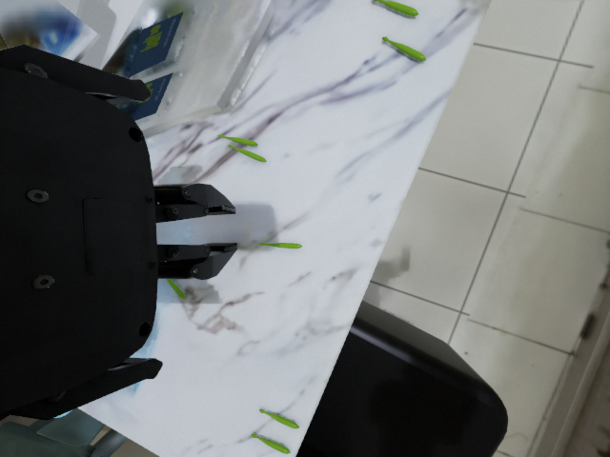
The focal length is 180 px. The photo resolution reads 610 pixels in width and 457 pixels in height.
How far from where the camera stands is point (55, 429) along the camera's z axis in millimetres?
414

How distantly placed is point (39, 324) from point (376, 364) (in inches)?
17.71

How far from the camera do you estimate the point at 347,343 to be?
1.197ft

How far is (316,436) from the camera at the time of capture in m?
0.378

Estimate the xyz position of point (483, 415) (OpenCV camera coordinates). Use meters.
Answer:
(0.331, 0.347, 0.339)

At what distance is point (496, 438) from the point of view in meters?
0.338

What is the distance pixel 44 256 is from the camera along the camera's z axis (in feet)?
0.127

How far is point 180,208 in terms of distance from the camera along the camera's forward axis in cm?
9.6

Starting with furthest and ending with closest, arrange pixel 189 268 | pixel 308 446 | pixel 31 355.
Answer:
pixel 308 446, pixel 189 268, pixel 31 355

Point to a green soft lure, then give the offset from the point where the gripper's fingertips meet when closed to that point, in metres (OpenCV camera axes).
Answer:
[396, 8], offset (0.160, -0.205, 0.004)

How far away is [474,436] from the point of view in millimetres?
342

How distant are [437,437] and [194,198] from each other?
1.897ft

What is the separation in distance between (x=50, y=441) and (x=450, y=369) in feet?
2.850

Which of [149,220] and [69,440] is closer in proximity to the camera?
[149,220]

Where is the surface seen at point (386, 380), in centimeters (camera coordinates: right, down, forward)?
(15.9, 29.8, 35.8)

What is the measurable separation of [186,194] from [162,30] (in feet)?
0.699

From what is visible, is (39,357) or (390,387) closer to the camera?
(39,357)

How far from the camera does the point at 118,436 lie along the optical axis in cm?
42.1
